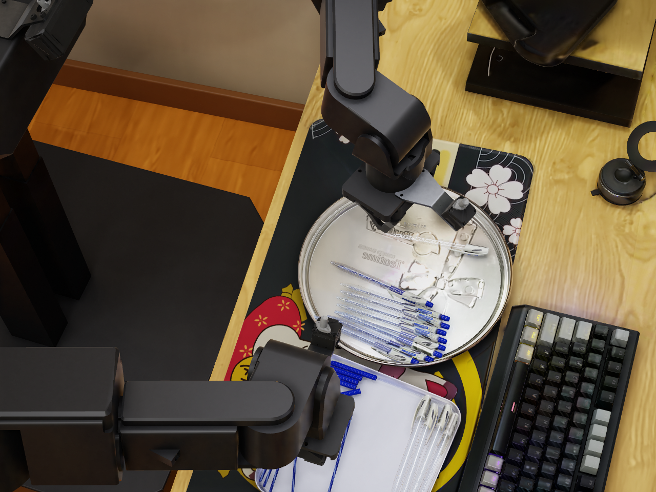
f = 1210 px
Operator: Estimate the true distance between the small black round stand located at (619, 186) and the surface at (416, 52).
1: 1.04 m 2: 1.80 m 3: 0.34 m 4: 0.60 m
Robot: 3
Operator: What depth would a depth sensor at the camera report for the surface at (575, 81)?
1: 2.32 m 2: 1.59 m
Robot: 2
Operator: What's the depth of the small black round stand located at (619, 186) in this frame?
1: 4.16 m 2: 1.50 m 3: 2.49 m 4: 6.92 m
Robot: 2
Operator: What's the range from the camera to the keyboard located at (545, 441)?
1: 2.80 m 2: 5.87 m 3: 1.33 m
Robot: 3
